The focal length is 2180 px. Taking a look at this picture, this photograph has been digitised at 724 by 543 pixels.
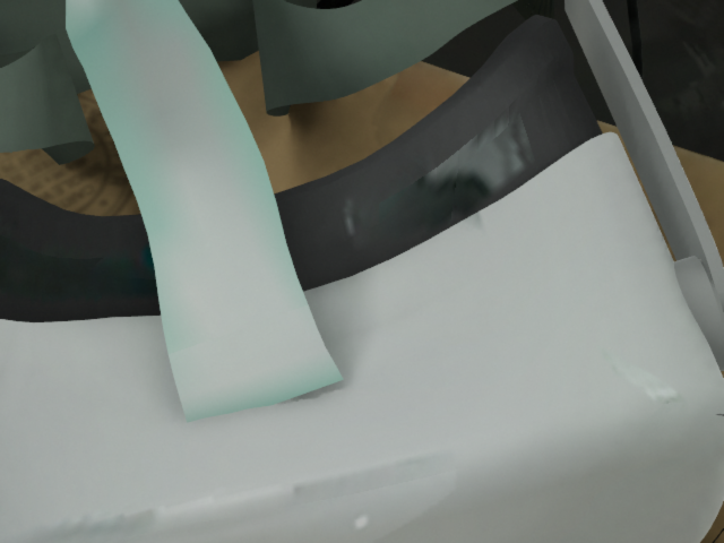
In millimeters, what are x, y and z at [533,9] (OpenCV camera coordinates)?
(42, -64, 534)

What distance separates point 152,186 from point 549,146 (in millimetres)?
91

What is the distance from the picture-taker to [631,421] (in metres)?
0.417

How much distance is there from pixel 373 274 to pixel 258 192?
0.037 m

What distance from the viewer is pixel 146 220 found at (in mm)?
408

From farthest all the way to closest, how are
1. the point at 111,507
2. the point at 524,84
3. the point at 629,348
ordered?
the point at 524,84 > the point at 629,348 > the point at 111,507

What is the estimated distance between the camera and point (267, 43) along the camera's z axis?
52.8cm

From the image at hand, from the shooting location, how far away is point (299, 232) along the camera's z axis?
0.431m

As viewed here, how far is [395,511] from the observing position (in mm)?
401

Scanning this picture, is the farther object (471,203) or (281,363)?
(471,203)

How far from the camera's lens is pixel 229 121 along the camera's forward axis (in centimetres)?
41.1

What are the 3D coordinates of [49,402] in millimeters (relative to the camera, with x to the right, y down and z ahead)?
(-59, 25, 413)

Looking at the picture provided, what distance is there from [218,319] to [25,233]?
0.164 feet

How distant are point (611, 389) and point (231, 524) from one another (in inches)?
3.09

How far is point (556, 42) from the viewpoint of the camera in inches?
18.61

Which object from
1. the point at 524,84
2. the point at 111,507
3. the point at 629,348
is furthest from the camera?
the point at 524,84

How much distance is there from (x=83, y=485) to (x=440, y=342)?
0.076 metres

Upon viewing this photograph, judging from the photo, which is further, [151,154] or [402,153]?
[402,153]

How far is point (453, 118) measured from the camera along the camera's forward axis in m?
0.444

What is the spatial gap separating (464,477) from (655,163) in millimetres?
108

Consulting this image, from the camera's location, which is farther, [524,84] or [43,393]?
[524,84]

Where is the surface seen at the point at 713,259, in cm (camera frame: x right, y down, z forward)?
(7.3, -0.2, 45.1)

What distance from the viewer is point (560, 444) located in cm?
41.0
